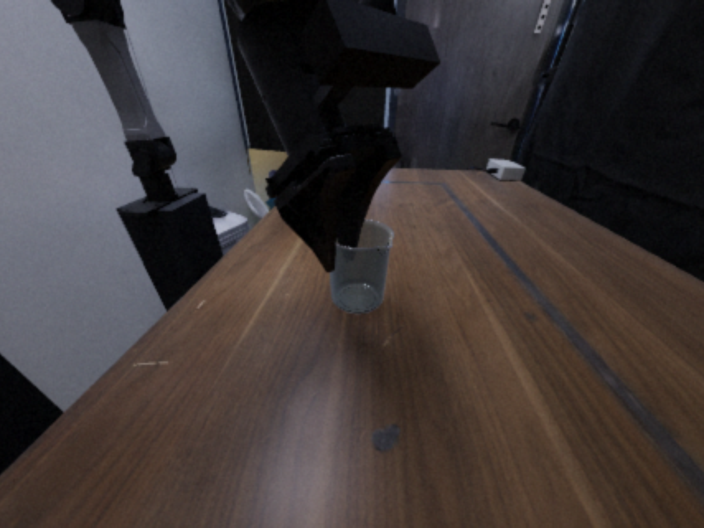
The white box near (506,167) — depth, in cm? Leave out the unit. 84.2
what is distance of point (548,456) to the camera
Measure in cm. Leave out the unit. 18.8
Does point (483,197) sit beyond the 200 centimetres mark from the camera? No
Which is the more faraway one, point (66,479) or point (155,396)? point (155,396)
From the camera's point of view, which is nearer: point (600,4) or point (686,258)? point (686,258)
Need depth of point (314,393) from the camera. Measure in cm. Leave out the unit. 22.6
